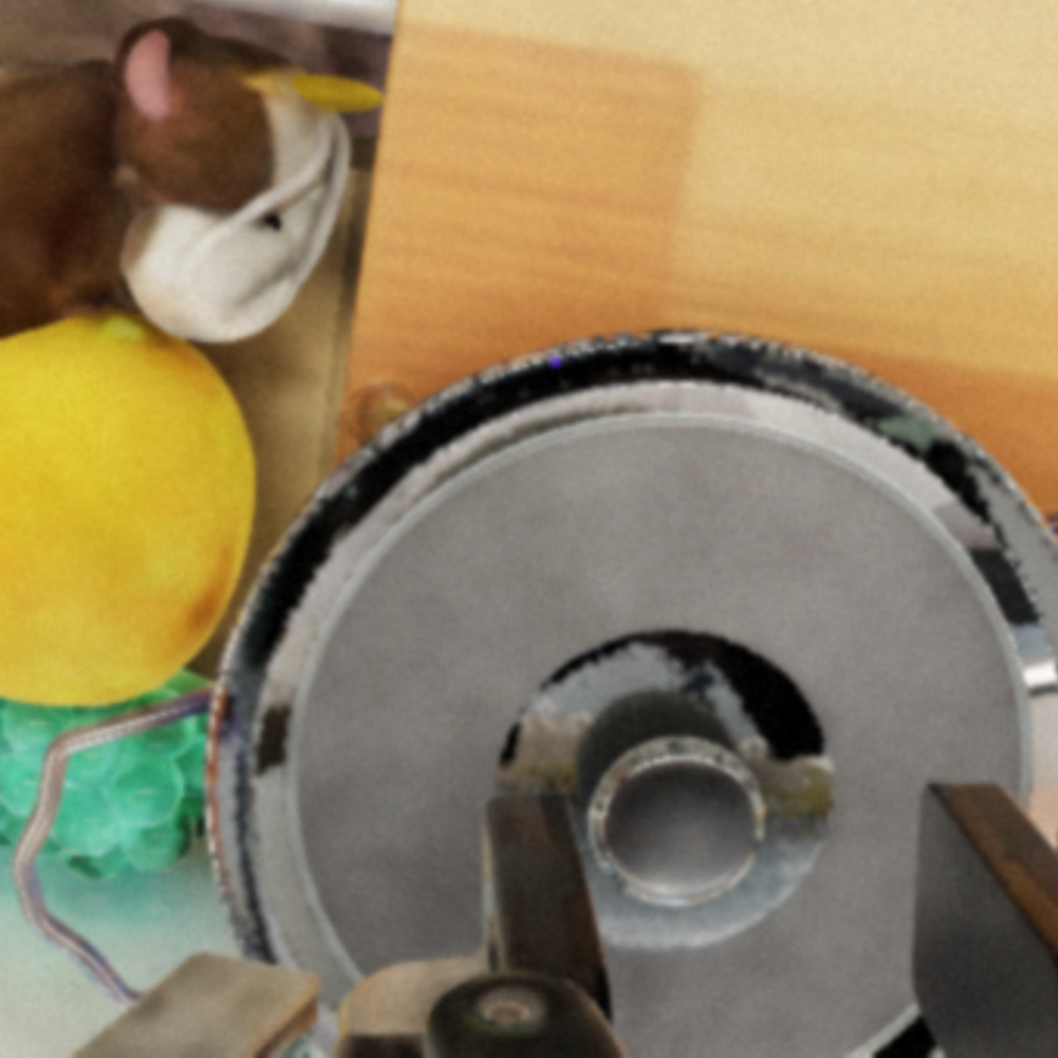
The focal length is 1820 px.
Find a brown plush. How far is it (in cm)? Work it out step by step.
Pixel: (126, 194)
Edge pixels: (152, 22), (152, 320)
Apparent size = 320 − 22 = 298 px
Physical size ≈ 4.1 cm
Distance from the camera = focal length × physical size ÷ apparent size = 1820 × 4.1 ÷ 298 = 25.0 cm
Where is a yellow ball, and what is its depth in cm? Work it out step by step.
Pixel: (101, 508)
Edge pixels: (51, 323), (51, 706)
Apparent size = 706 − 323 = 383 px
Physical size ≈ 5.8 cm
Distance from the camera = focal length × physical size ÷ apparent size = 1820 × 5.8 ÷ 383 = 27.6 cm
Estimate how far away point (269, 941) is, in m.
0.199
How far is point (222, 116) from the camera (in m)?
0.250
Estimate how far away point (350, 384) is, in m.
0.219
